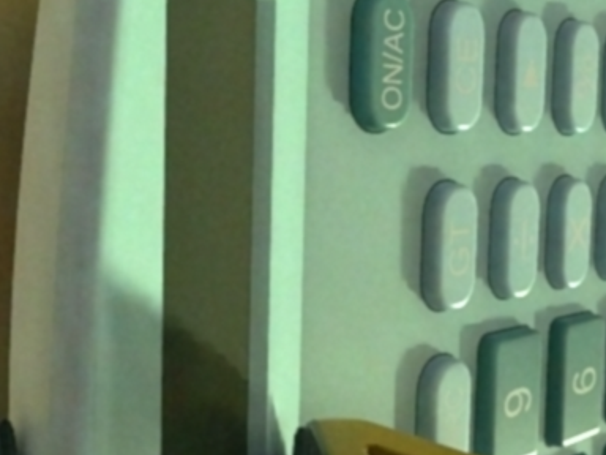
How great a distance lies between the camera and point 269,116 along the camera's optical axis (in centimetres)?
9.0

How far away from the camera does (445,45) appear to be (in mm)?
111

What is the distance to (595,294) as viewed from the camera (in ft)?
0.48

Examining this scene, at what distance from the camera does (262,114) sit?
0.09 m

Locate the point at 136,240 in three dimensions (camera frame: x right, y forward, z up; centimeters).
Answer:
(-1.2, 6.8, -0.1)

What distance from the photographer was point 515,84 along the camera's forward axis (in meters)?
0.12

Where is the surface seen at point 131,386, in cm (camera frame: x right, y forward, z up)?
(-1.3, 6.9, -1.2)

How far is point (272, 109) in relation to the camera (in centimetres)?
9.0

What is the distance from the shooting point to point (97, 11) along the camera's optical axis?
6.4 cm

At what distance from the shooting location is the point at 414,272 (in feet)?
0.37

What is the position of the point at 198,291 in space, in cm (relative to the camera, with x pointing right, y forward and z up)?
(-0.9, 8.0, -0.5)

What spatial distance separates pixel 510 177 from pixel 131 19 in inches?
2.86

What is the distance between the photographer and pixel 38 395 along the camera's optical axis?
7.2 centimetres
